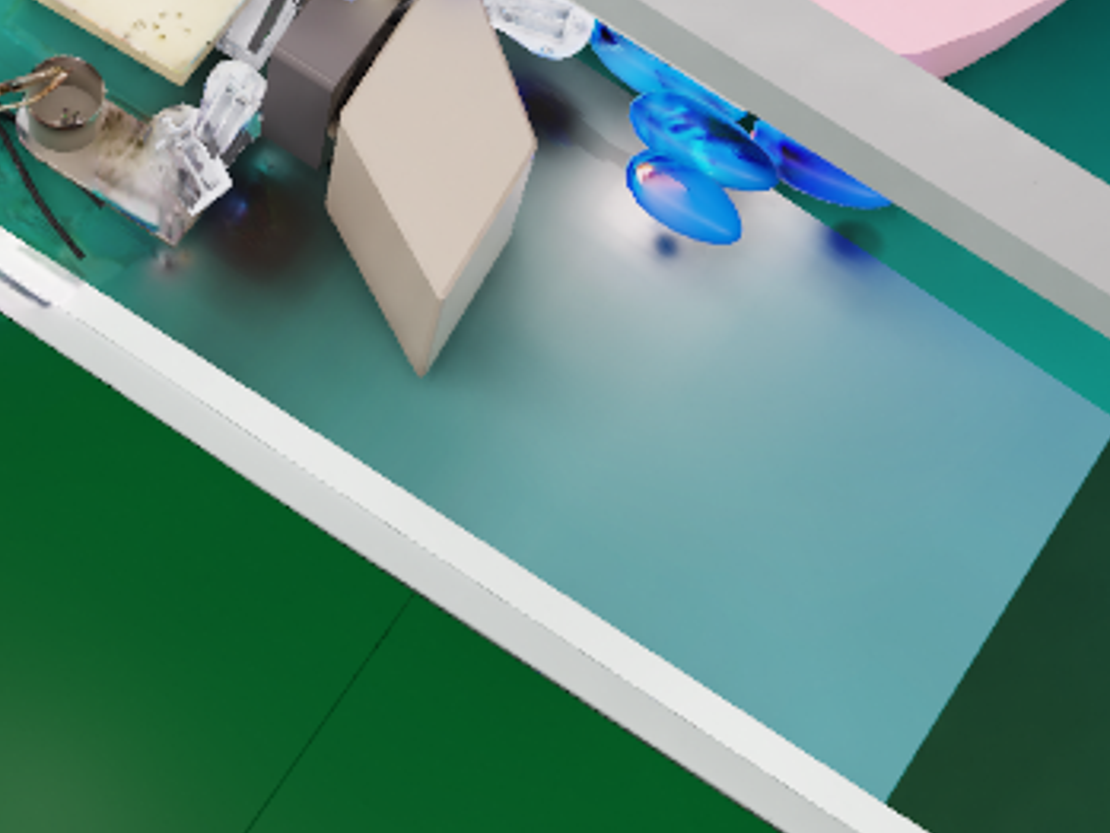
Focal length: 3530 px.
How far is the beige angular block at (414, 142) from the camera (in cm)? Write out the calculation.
Real size: about 13.9 cm
Edges: (347, 101), (517, 206)
Size in the image = sqrt((517 - 347)^2 + (206 - 101)^2) = 200 px
Depth = focal length * real size / size in the image = 3530 * 13.9 / 200 = 245.3 cm
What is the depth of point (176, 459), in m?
2.396
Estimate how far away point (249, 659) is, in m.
2.347
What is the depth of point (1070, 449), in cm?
247.6
